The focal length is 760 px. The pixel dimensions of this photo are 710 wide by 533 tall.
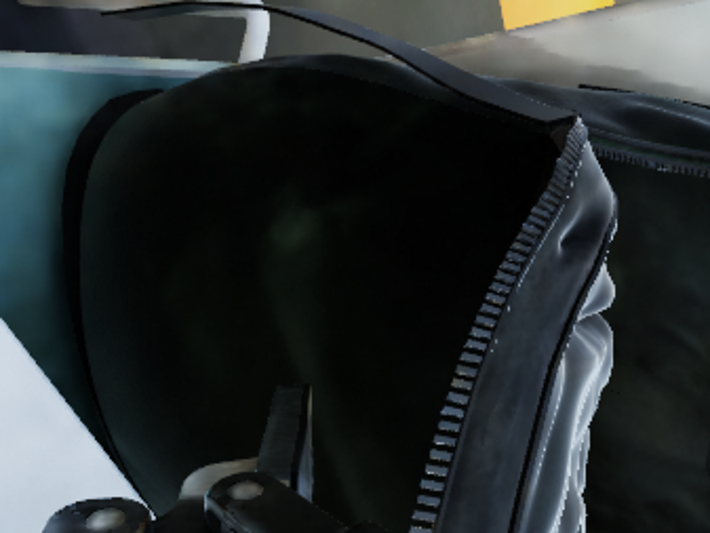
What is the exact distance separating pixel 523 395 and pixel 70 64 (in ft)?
1.051

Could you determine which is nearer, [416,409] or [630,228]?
[416,409]

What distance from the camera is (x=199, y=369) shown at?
0.359m

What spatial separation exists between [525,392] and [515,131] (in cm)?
17.0

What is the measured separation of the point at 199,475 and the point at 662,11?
331 millimetres

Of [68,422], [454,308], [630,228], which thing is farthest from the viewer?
[630,228]

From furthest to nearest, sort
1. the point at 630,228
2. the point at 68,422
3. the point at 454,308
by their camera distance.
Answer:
the point at 630,228 > the point at 454,308 > the point at 68,422

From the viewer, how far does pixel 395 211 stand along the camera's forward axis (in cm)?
33.2

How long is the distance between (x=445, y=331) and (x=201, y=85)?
16.6 centimetres

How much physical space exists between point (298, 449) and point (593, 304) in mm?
126

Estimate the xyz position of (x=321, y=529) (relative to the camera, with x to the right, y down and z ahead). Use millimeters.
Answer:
(-4, 35, 102)

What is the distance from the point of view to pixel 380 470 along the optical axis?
14.02 inches

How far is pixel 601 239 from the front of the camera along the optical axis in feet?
0.727

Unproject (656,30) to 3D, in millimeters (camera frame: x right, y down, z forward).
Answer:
(150, -116, 371)

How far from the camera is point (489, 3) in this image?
1590 millimetres

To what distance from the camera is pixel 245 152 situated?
0.340 m

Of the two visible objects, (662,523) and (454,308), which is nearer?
(454,308)

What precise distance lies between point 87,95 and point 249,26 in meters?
0.156

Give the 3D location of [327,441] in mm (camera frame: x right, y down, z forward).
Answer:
(-11, 81, 352)

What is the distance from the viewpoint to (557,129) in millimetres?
306

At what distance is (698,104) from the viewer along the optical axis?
1.264 feet

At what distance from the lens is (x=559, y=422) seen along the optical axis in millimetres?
210
